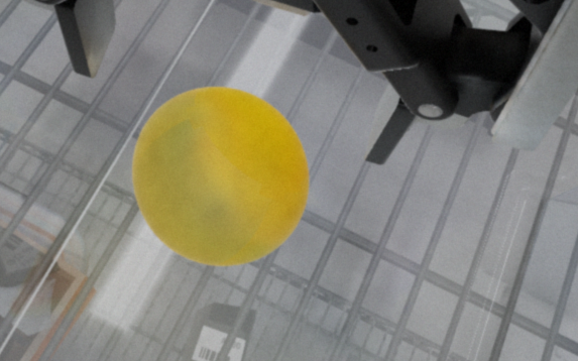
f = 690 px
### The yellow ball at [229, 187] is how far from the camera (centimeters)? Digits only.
22.6

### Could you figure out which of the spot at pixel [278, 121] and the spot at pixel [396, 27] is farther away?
spot at pixel [278, 121]

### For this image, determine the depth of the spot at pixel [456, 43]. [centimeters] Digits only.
16.8

